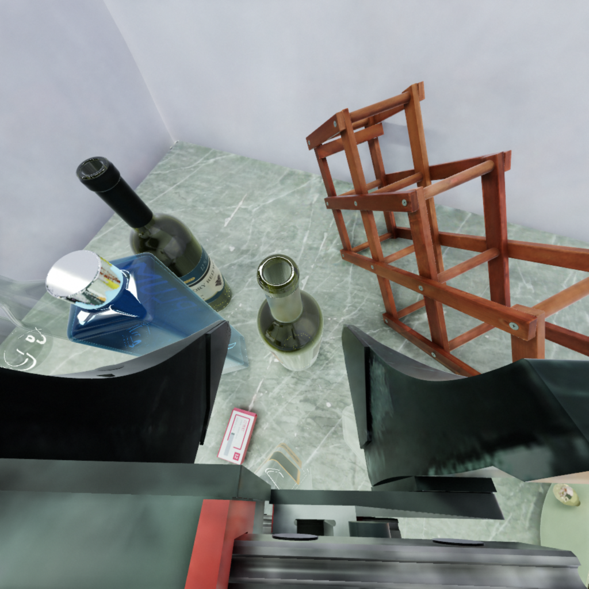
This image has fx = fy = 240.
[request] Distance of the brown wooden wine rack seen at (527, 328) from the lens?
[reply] Close to 189 millimeters.
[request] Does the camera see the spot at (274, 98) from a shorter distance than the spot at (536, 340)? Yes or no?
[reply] No
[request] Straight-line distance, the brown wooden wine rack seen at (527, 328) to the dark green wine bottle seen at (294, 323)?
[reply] That's roughly 188 millimeters.
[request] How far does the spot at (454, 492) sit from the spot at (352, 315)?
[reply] About 387 millimeters.
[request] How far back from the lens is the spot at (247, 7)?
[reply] That's 389 millimeters.
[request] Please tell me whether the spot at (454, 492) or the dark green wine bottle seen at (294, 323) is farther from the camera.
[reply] The dark green wine bottle seen at (294, 323) is the more distant one.
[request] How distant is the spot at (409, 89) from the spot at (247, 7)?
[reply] 311 millimeters
